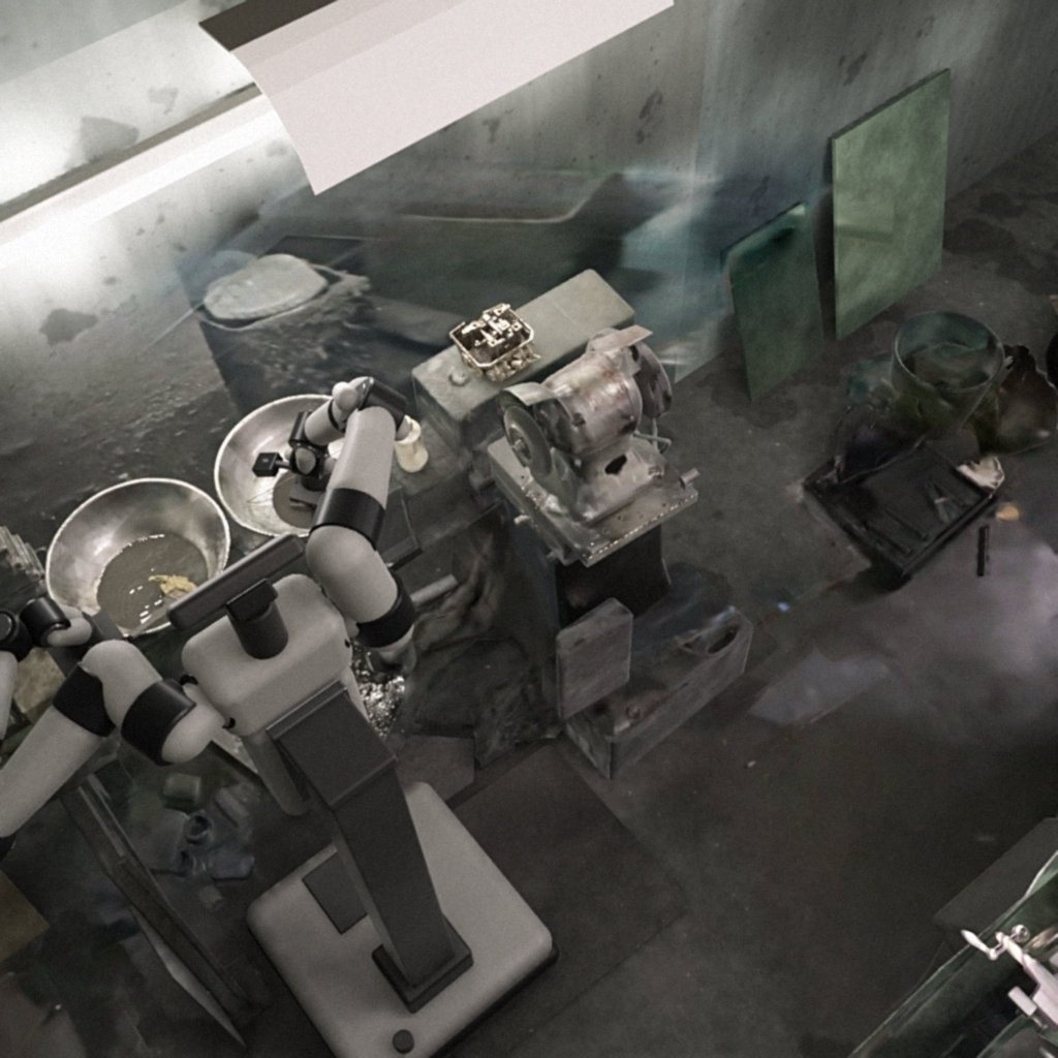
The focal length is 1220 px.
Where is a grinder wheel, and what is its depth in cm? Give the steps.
Position in the image: (532, 442)
Edges: (509, 406), (550, 474)
Span in the image = √((550 - 509)² + (474 - 406)²) = 79 px
Actual span ≈ 12.9 cm
Distance from the camera = focal length · actual span / span in the image = 1220 · 12.9 / 79 = 199.2 cm
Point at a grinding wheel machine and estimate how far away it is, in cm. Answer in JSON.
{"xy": [570, 406], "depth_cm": 195.9}
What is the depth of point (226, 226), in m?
2.094
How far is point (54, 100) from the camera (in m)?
1.744
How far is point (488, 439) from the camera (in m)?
2.304
